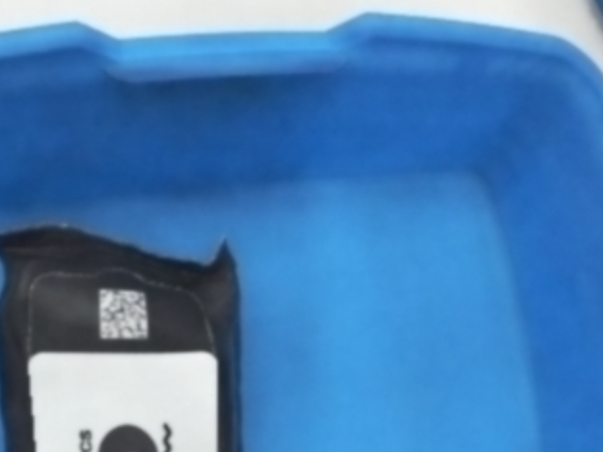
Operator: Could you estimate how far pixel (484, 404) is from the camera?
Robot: 222 mm
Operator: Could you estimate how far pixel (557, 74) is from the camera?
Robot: 203 mm
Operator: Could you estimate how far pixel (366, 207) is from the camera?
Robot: 234 mm
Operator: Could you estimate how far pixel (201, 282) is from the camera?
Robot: 174 mm
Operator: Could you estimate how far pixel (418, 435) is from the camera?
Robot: 208 mm
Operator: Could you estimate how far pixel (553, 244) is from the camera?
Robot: 224 mm
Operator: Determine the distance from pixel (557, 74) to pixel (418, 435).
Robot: 154 mm
